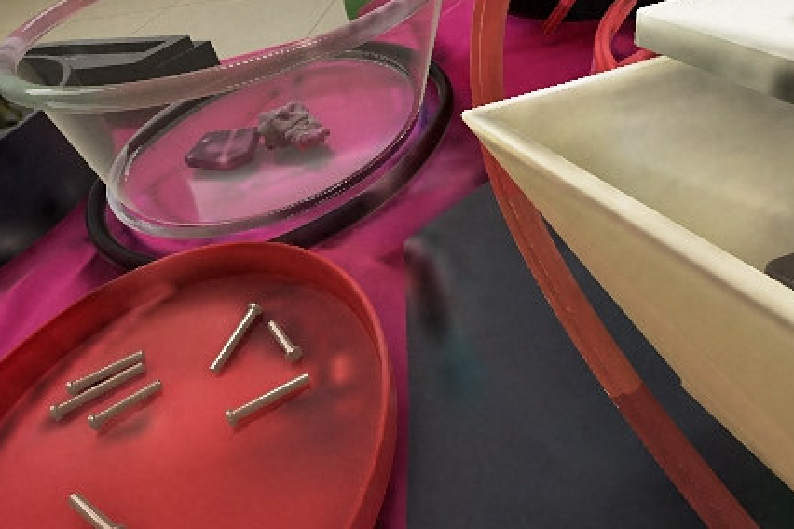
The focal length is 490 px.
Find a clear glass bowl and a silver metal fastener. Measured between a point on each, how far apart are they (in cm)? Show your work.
Clear glass bowl: pixel (256, 86), depth ~ 12.4 cm
Silver metal fastener: pixel (246, 406), depth ~ 11.1 cm
Offset in the image plane ~ 7.6 cm
Depth offset = 12.4 - 11.1 = 1.3 cm
Distance = sqrt(offset in the image plane**2 + depth offset**2) = sqrt(7.6**2 + 1.3**2) = 7.7 cm
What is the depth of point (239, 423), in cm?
11.2
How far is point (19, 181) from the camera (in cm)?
17.7
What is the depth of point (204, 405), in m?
0.117
